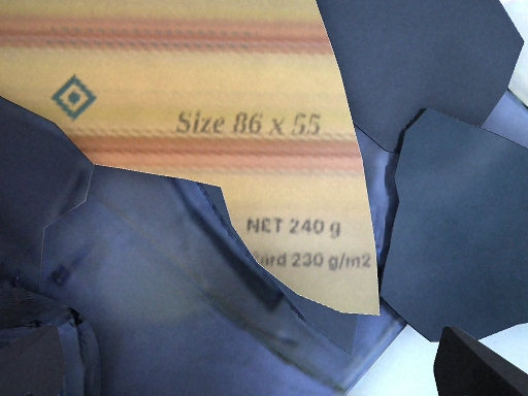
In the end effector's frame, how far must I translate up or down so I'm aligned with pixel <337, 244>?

down 1.1 inches

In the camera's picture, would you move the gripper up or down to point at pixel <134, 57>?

up

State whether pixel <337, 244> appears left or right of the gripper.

right

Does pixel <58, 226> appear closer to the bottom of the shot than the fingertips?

no

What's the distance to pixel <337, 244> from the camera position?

roughly 7.9 inches

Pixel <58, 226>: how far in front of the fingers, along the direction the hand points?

roughly 3.6 inches

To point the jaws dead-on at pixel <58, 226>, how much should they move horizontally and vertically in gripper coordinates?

left 3.5 inches, then down 0.9 inches

